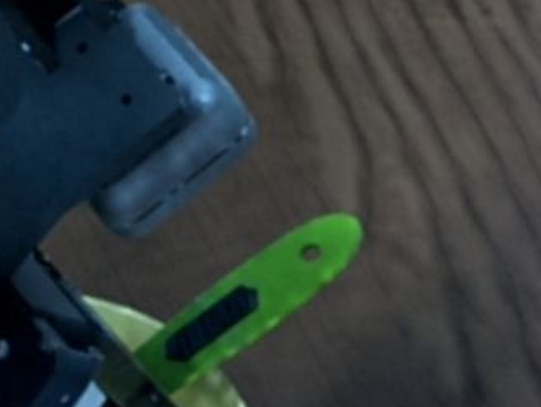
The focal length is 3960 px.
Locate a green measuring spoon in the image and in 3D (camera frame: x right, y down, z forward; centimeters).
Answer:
[253, 309], at (-0.4, 2.6, 98.8)

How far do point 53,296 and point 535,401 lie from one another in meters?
0.190

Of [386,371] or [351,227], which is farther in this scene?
[386,371]

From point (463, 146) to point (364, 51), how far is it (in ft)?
0.159

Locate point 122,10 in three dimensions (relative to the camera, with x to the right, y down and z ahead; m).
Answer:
(-0.034, -0.045, 0.920)

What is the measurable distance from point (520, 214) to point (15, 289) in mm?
243

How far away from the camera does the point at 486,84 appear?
1.142 m

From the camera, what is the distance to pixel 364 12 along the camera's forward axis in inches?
45.83

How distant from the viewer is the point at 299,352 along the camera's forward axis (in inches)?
41.98

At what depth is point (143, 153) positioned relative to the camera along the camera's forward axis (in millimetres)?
897

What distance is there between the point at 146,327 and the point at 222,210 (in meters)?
0.103

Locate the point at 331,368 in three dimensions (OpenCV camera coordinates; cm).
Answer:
(1.6, 4.4, 106.2)

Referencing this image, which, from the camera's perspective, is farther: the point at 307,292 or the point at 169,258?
the point at 169,258

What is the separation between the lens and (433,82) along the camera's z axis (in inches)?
44.97

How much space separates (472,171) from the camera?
1116 mm

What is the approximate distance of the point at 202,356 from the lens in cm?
98.5

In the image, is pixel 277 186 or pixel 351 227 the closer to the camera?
pixel 351 227

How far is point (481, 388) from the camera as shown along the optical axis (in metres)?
1.056
